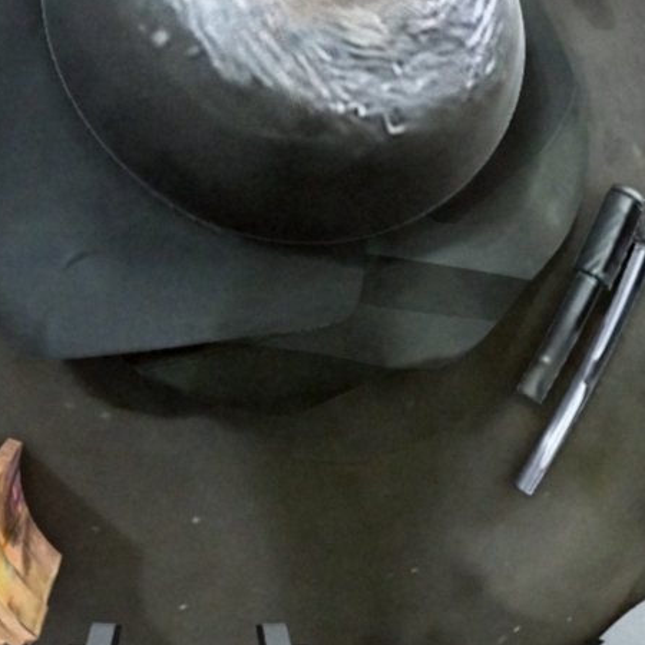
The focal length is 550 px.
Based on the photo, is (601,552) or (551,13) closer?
(551,13)

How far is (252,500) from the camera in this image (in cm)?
24.4

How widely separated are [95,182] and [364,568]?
0.223 metres

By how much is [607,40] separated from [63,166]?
10.96 inches

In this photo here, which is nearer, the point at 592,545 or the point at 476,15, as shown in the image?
the point at 476,15

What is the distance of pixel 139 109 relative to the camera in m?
0.168

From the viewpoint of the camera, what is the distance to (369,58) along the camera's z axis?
0.541 feet

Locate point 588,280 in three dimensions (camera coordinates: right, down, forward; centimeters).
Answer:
(13.0, -2.4, 25.2)

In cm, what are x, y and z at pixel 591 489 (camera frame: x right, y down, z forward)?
(16.5, 9.1, 29.7)

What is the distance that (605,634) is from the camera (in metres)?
0.324

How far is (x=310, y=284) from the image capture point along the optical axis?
8.66 inches

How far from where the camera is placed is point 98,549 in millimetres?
230

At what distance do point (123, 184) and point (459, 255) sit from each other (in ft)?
0.466

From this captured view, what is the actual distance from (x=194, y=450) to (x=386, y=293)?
10.7cm

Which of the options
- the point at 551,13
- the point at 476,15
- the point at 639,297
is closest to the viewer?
the point at 476,15

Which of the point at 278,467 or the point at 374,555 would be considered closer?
the point at 278,467

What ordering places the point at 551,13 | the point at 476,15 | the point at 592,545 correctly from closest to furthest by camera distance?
the point at 476,15 < the point at 551,13 < the point at 592,545

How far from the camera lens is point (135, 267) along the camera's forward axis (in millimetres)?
196

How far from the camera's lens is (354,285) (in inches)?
8.87

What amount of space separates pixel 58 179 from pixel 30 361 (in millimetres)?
78

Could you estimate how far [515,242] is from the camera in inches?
9.76

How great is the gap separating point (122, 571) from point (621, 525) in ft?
1.001

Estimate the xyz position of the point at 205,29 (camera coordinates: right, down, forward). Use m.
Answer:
(-0.031, -0.090, 0.151)
